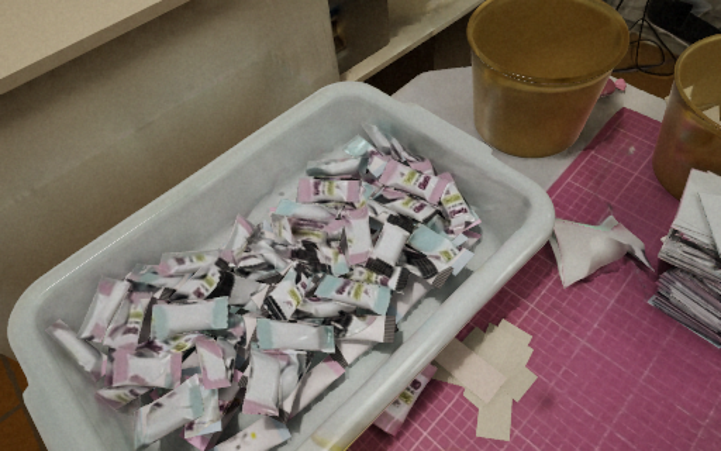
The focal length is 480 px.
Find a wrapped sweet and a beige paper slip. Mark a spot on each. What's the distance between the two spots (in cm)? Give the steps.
Wrapped sweet: at (313, 195), depth ≈ 48.3 cm
Beige paper slip: at (456, 354), depth ≈ 42.1 cm
Difference in the image plane ≈ 19.3 cm
Depth difference = 48.3 − 42.1 = 6.2 cm
Total distance = √(difference in the image plane² + depth difference²) = √(19.3² + 6.2²) = 20.3 cm
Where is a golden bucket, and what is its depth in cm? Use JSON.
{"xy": [569, 64], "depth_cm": 57.4}
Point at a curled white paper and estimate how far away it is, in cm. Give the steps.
Position in the image: (579, 255)
Edge pixels: (554, 254), (639, 238)
Size in pixels = √((639 − 554)² + (254 − 238)²) = 86 px
True size ≈ 8.0 cm
Distance = focal length × true size ÷ size in pixels = 480 × 8.0 ÷ 86 = 44.7 cm
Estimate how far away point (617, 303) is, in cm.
43.8
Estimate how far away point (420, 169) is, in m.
0.491
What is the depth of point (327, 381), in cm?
40.4
